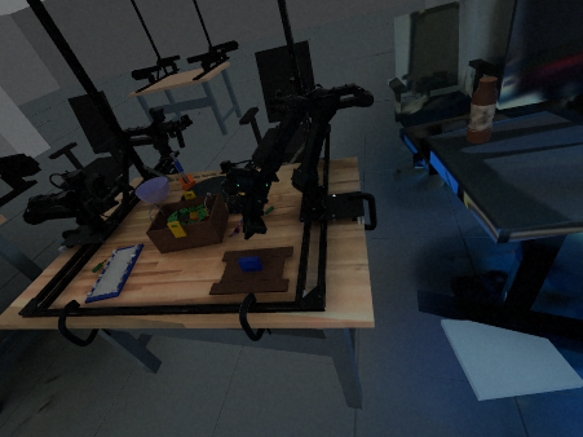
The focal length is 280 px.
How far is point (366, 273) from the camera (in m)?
0.76
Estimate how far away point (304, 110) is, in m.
0.78
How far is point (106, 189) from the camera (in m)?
1.04
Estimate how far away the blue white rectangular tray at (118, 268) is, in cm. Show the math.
Actual span ≈ 23.2 cm
Edges: (99, 301), (132, 245)
Apparent span = √((132 − 99)² + (301 − 245)²) = 65 px
Distance from the camera = focal length × actual span ÷ apparent span = 280 × 23.2 ÷ 65 = 99.9 cm
